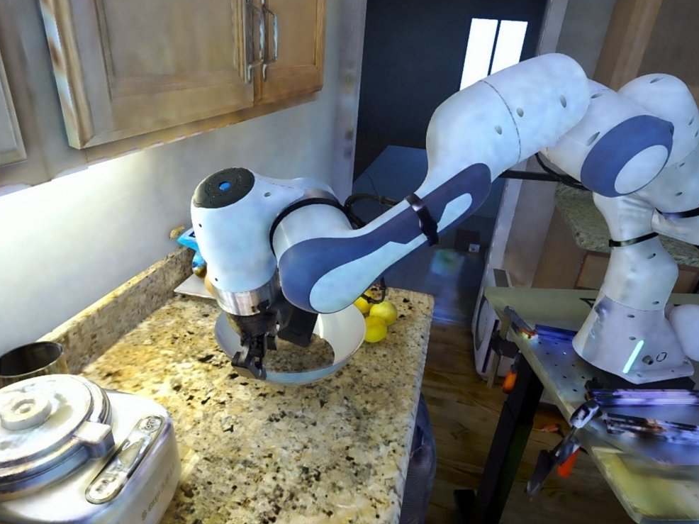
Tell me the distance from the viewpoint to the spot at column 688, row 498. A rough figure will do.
69 centimeters
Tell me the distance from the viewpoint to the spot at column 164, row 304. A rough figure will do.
107 centimeters
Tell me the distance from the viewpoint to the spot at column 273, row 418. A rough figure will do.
78 centimeters
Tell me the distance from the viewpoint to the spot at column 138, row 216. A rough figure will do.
96 centimeters
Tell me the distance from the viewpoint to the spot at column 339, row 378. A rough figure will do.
89 centimeters
